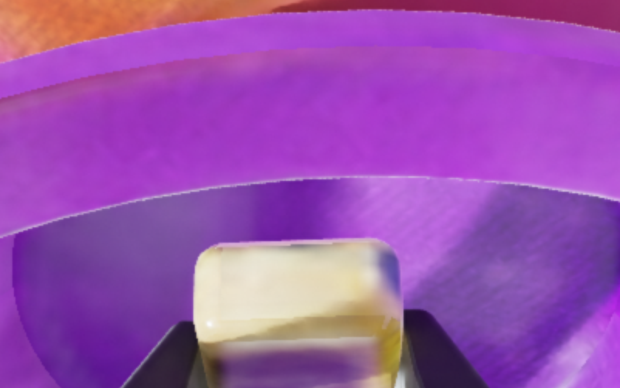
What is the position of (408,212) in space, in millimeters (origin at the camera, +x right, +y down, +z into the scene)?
(14, 3, 155)

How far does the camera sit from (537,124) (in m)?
0.071

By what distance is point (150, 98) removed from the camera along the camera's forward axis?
2.71 inches

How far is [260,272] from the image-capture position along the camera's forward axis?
0.098 metres

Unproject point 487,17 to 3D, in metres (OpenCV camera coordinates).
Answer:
(0.011, -0.011, 0.069)

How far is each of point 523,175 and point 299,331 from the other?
1.24 inches

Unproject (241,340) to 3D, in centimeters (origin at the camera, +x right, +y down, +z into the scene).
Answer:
(-0.6, 1.3, 9.8)

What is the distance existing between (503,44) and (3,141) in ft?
0.108

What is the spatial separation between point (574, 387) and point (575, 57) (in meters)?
0.118

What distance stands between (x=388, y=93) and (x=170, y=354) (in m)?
0.043

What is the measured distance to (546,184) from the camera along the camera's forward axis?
0.242 ft

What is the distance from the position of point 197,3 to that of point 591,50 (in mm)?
77

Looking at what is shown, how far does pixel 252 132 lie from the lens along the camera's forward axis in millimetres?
70

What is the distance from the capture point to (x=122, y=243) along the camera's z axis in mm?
158

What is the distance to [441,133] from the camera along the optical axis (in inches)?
2.79

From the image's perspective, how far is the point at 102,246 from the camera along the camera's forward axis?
0.518 ft

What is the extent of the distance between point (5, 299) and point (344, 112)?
0.104 meters

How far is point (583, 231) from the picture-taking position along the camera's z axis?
15.8 centimetres
